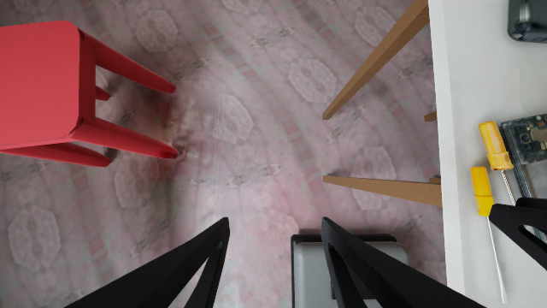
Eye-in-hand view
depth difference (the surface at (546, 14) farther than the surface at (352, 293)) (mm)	106
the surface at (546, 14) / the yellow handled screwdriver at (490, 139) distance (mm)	155
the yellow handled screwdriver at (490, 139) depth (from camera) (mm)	181
